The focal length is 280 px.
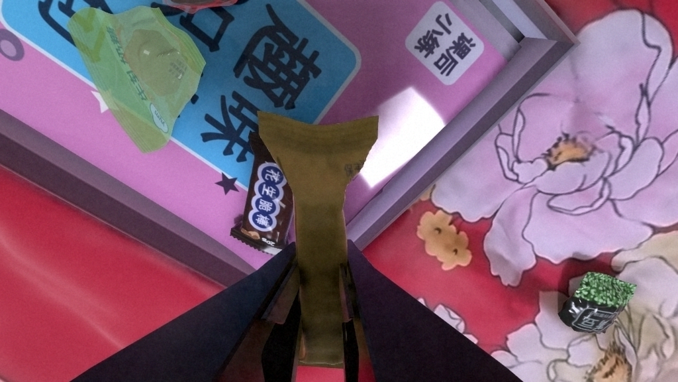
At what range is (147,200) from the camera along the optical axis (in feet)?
0.672

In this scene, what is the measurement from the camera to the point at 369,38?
0.479 feet

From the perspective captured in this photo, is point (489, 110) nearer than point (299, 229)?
No

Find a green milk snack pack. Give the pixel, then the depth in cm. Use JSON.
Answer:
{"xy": [114, 48], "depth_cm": 15.1}

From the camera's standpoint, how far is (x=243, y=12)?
0.476ft

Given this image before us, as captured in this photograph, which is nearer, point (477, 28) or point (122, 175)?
point (477, 28)

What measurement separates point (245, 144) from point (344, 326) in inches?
4.96

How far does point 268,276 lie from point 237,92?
0.125 m

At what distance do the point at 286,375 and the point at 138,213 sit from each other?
0.168m

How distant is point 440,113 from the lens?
0.159 metres

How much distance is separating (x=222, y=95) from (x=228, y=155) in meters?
0.037

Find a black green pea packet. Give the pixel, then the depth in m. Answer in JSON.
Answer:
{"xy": [604, 308], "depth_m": 0.192}

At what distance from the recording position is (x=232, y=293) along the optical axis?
0.066 m

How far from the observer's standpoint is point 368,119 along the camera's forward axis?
0.254ft

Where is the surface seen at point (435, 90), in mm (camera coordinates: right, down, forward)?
(52, -54, 154)

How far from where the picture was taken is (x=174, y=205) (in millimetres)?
201

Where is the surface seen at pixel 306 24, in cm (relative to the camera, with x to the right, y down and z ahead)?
(-1.6, -8.5, 14.6)

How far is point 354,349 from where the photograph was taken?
3.54 inches

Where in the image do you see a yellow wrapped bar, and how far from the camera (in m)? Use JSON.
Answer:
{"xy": [318, 191], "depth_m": 0.076}

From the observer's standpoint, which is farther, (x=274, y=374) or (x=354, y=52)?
(x=354, y=52)
